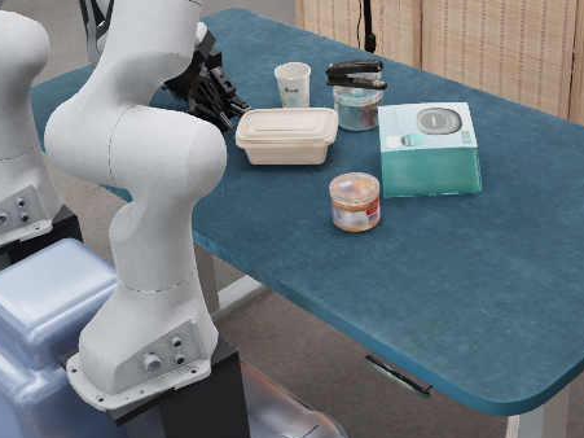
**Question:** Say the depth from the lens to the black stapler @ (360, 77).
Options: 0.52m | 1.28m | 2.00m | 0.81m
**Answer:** 2.00m

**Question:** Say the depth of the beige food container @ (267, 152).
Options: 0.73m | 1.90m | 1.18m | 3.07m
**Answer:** 1.90m

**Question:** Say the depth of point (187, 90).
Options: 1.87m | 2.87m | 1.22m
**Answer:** 1.87m

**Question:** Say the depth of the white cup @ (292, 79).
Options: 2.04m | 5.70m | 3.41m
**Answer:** 2.04m

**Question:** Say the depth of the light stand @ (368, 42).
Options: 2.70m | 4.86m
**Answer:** 2.70m

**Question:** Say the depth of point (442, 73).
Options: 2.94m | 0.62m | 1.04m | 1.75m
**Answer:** 2.94m

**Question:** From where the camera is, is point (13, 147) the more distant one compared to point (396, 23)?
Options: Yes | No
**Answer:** No

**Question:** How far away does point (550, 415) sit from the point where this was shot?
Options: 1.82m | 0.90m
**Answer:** 1.82m

